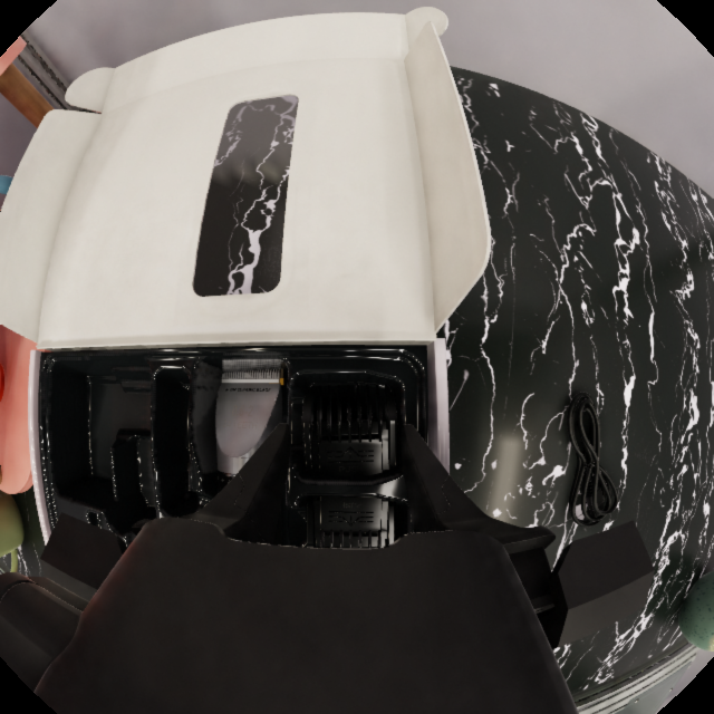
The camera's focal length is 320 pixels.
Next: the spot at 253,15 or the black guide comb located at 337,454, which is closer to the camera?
The black guide comb located at 337,454.
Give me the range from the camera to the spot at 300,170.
15.3 cm.
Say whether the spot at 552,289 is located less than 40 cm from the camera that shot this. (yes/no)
Yes.
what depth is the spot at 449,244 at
12.6 cm.
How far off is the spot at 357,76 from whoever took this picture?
16.1 cm.
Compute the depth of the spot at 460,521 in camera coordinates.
8.5 cm.
